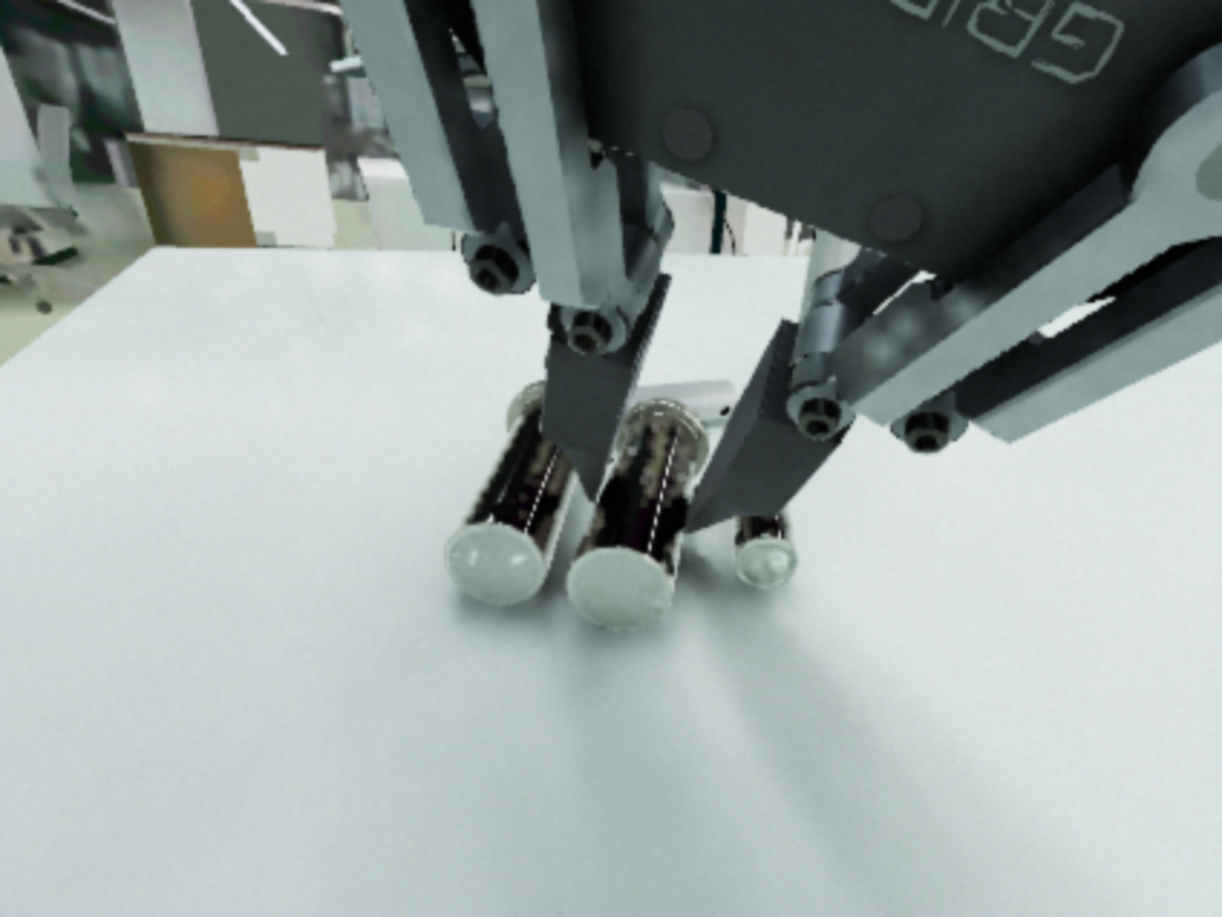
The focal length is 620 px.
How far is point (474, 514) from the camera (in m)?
0.116
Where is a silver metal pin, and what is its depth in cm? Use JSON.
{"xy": [644, 537], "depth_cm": 11.3}
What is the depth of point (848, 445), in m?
0.212
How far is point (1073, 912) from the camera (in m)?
0.079
